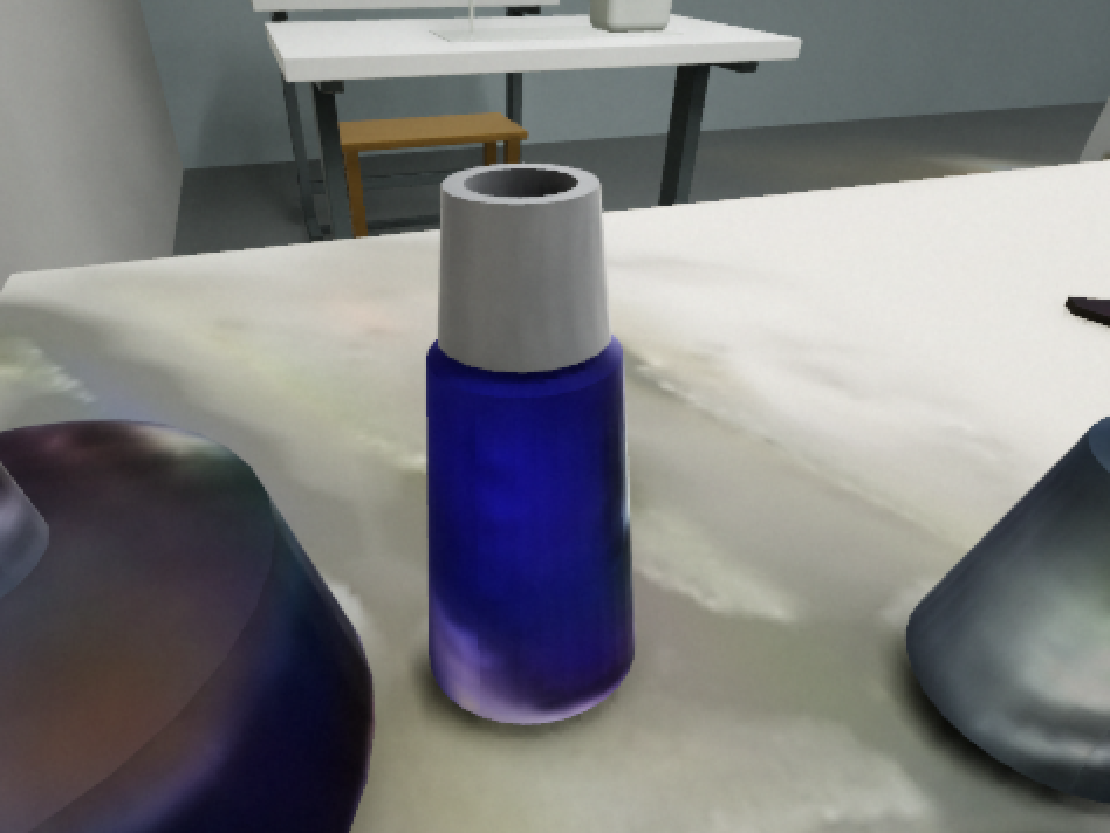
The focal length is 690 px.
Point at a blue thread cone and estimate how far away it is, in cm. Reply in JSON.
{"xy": [502, 522], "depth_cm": 13.8}
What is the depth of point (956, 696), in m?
0.17
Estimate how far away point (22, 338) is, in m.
0.34
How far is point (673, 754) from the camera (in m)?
0.17
